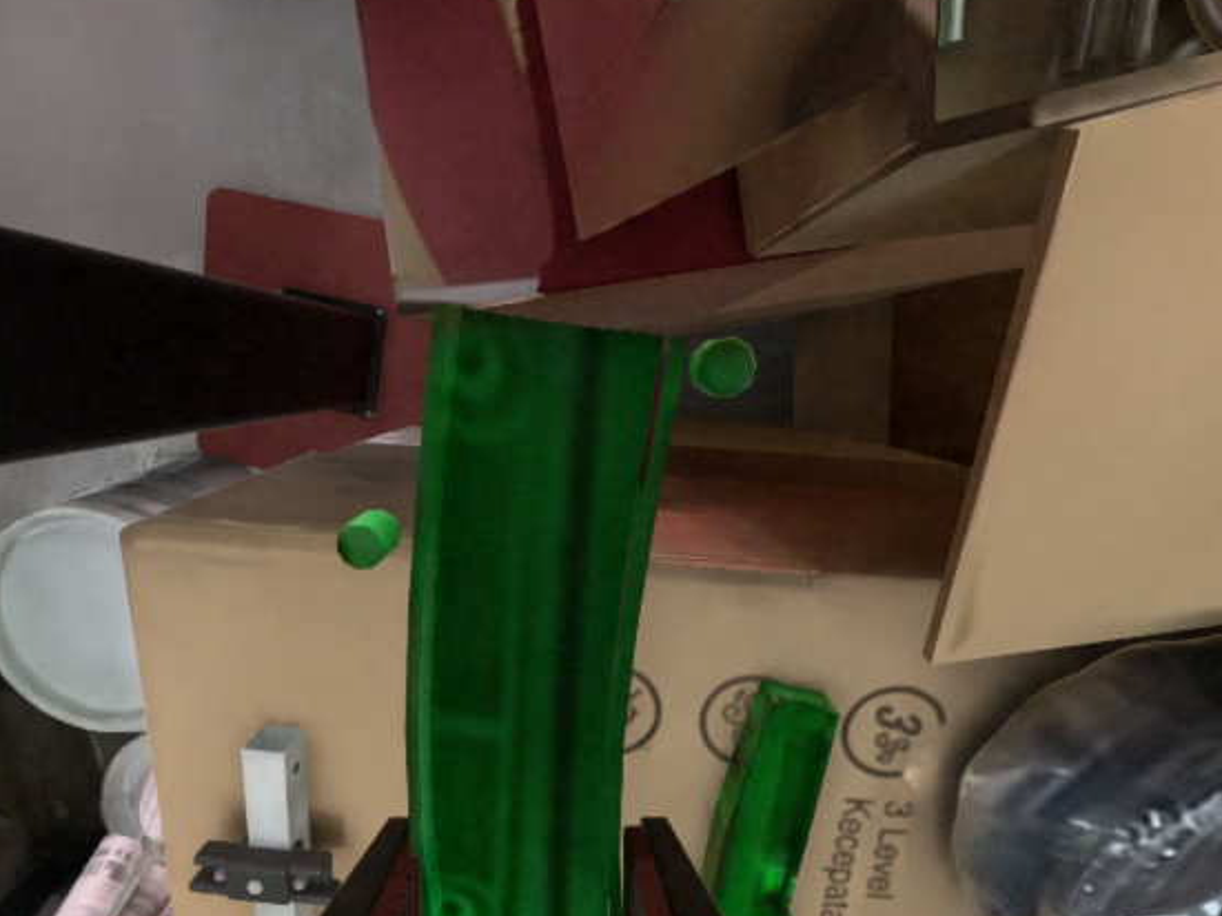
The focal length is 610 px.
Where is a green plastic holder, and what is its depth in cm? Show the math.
Pixel: (770, 784)
Edges: (708, 836), (804, 853)
Size in pixels = sqrt((804 - 708)**2 + (853 - 836)**2) = 97 px
Real size ~ 3.3 cm
Depth = focal length * real size / size in pixels = 610 * 3.3 / 97 = 20.8 cm
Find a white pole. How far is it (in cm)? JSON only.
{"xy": [282, 857], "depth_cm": 22.0}
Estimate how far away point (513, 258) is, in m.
0.227
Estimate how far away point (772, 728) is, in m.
0.206
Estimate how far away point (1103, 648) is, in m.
0.203
